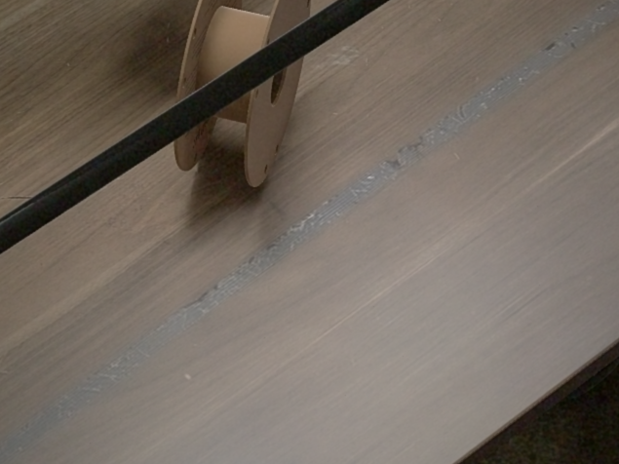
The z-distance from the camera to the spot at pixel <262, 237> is 303 centimetres.
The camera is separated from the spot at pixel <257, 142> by 298 centimetres.
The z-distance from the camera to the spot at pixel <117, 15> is 319 centimetres.
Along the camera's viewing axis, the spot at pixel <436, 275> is 301 centimetres out.
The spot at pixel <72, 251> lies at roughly 302 centimetres from the camera.
